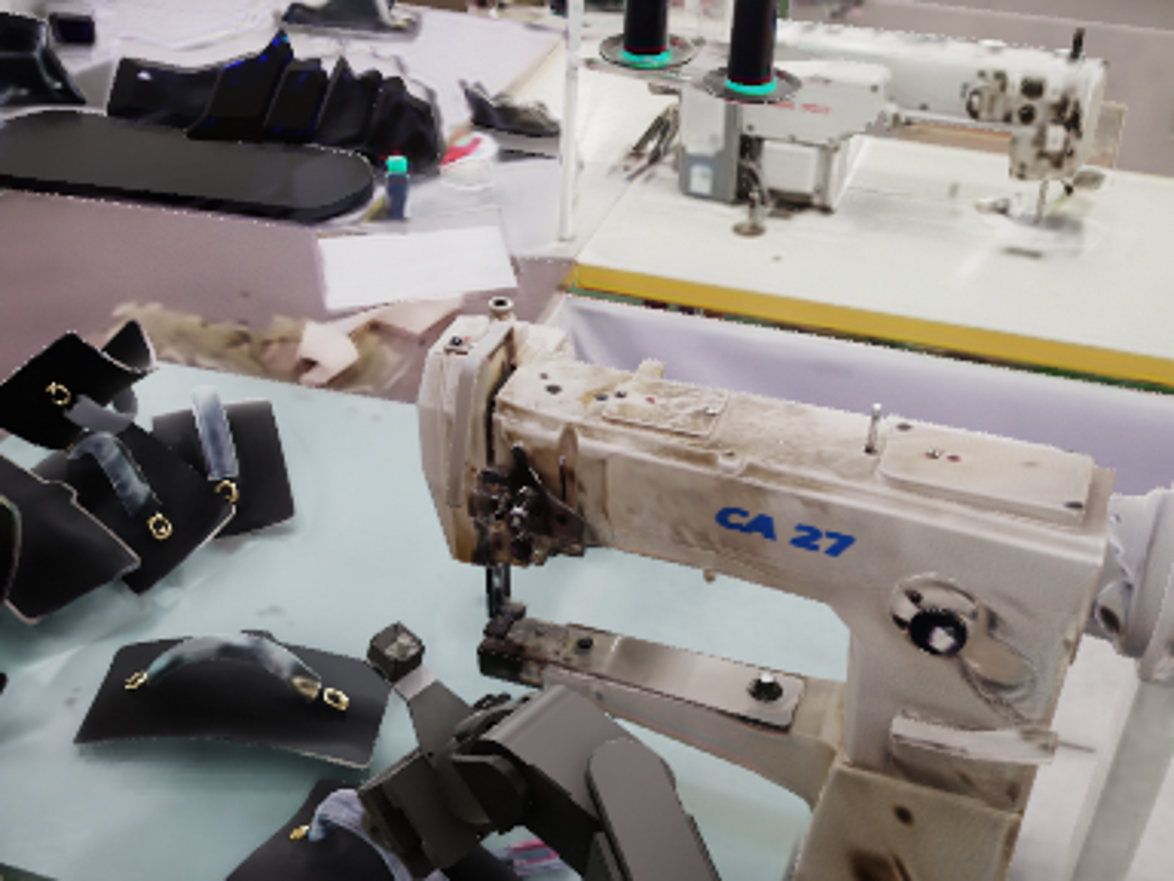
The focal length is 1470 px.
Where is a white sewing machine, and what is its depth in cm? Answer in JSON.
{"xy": [930, 683], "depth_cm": 94.3}
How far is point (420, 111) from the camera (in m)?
2.134
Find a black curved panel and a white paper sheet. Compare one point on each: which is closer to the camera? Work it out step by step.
Black curved panel: at (47, 393), depth ≈ 136.4 cm
White paper sheet: at (380, 273), depth ≈ 186.7 cm
Depths: 136.4 < 186.7
Closer: black curved panel
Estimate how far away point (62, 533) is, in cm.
135.0
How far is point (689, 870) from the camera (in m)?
0.737
